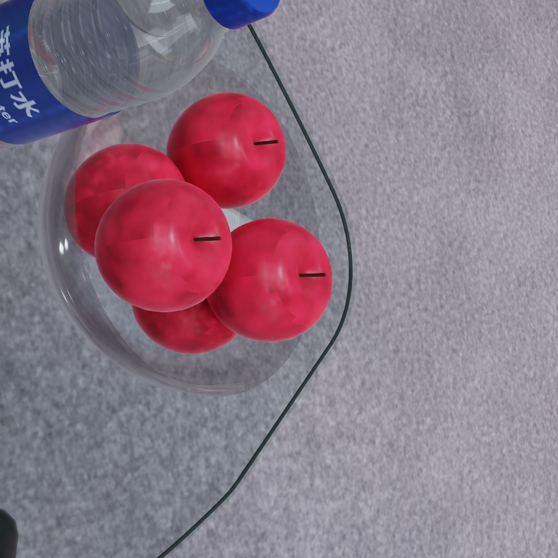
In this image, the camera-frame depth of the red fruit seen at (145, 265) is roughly 0.63 m.
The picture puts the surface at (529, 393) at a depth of 1.82 m.
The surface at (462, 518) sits 1.65 m from the camera.
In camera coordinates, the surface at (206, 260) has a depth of 0.65 m.
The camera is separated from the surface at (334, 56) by 1.59 m.
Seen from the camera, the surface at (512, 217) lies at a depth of 1.85 m.
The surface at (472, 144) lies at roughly 1.80 m from the camera.
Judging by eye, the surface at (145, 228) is 0.63 m from the camera.
